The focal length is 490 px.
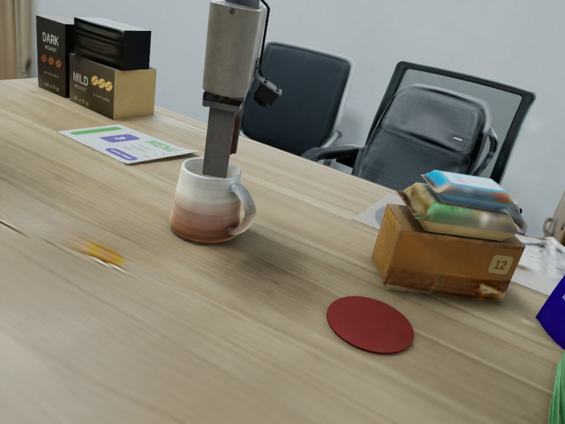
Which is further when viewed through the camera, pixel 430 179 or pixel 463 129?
pixel 463 129

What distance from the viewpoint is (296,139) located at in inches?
75.61

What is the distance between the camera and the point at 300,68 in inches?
75.25

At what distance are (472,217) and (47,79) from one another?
94.6cm

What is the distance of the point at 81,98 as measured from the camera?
1.025 meters

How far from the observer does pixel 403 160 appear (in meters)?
1.445

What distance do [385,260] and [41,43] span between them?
894mm

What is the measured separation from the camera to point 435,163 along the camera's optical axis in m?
1.406

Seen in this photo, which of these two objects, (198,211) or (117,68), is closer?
(198,211)

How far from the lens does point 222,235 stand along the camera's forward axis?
0.607 meters

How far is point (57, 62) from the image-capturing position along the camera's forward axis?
1044 millimetres

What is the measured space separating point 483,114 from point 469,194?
0.938 meters

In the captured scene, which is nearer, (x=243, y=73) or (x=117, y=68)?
(x=243, y=73)

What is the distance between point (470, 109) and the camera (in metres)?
1.377

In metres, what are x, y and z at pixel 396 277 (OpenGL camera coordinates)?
(0.134, -0.077, -0.579)

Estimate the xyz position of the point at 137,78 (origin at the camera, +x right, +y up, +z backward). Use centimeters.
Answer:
(-29.1, 26.8, -99.1)

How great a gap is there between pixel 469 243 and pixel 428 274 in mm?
59
